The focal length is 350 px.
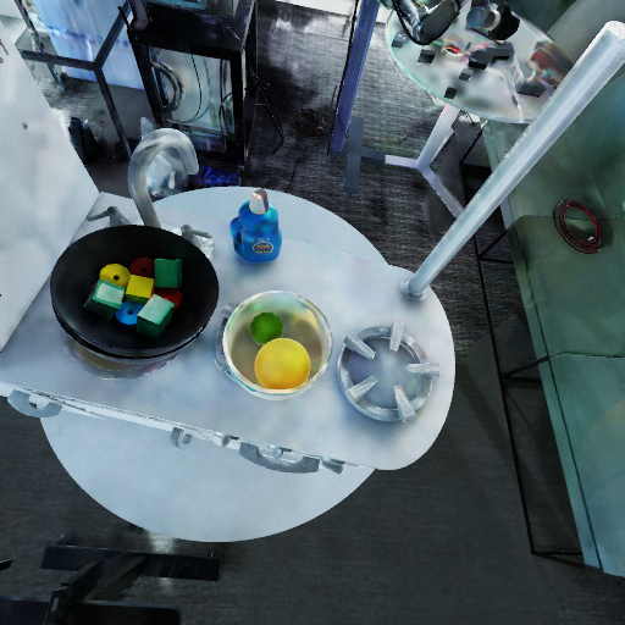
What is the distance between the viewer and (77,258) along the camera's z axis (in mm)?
402

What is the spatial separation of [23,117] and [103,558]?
1.410 m

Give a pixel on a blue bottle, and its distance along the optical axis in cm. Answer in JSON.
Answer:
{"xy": [249, 232], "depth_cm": 46.2}

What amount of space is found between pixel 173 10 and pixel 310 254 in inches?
59.93

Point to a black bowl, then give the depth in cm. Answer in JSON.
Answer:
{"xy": [106, 242], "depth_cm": 42.6}

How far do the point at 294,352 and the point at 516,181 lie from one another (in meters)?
0.279

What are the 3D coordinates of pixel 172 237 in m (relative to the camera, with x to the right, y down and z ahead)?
(-0.179, -0.096, 0.450)

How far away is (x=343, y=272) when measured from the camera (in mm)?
549

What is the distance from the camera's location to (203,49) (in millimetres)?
1461

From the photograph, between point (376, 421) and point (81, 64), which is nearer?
point (376, 421)

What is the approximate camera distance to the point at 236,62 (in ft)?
4.934

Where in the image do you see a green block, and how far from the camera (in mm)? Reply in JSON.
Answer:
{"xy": [154, 316], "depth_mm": 408}

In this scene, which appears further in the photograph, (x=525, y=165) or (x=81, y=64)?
(x=81, y=64)

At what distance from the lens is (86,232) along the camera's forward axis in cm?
51.6

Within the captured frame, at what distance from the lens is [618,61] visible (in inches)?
9.48

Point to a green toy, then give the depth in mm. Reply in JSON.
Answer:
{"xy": [266, 321], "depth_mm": 429}

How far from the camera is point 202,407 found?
0.438 m

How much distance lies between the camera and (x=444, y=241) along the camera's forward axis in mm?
437

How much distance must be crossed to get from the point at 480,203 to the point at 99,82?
179.0cm

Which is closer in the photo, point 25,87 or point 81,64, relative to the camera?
point 25,87

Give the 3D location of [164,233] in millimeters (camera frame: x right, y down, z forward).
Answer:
(-188, -100, 447)
